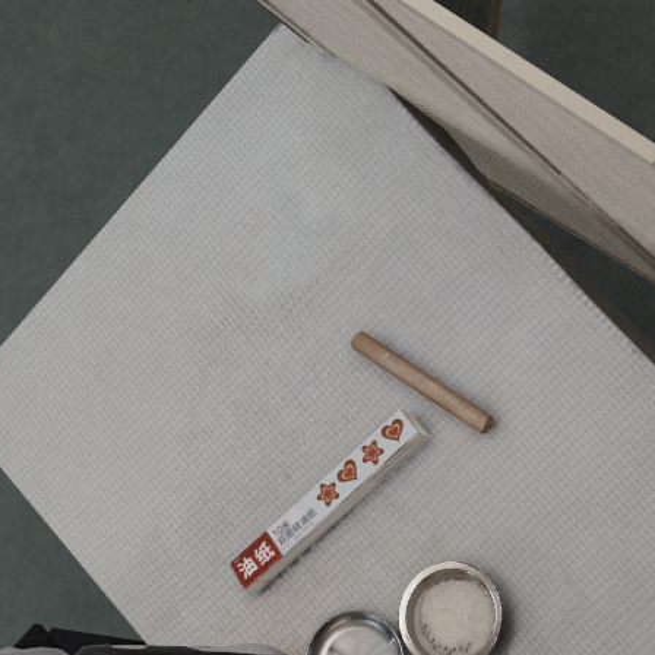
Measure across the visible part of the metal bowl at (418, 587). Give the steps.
True span ≈ 13.7 cm
Opposite edges: (397, 616), (501, 616)
Span in the image = 501 - 397 = 104 px
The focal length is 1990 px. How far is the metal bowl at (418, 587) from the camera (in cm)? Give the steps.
Distance = focal length × true span / span in the image = 1990 × 13.7 / 104 = 262.1 cm
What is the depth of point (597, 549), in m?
2.45
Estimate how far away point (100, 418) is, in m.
2.78
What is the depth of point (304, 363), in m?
2.66
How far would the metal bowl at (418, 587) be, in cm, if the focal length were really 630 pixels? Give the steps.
Distance = focal length × true span / span in the image = 630 × 13.7 / 104 = 83.0 cm
